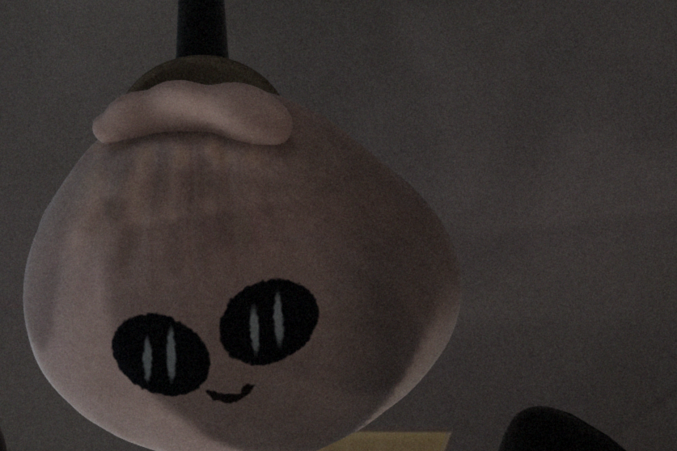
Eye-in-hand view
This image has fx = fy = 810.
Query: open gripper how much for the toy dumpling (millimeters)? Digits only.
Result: 81
